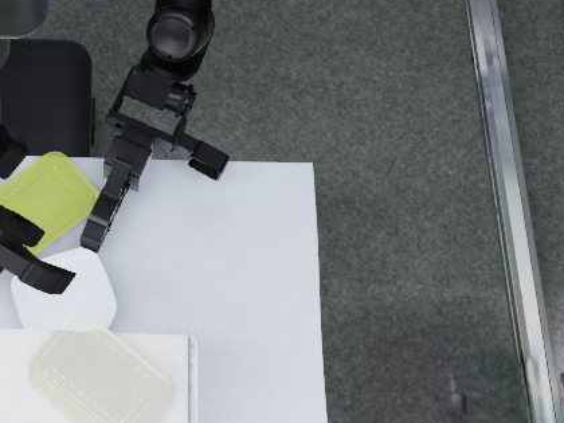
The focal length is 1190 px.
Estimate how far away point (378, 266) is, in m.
2.341
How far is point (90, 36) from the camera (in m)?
2.501
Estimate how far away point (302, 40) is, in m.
2.534
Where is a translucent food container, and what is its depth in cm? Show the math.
Location: (85, 384)
Edges: (69, 419), (130, 347)
Apparent size = √((130 - 69)² + (419 - 347)²) = 94 px
Real size ≈ 10.8 cm
Distance from the camera = focal length × real size / apparent size = 1190 × 10.8 / 94 = 136.7 cm
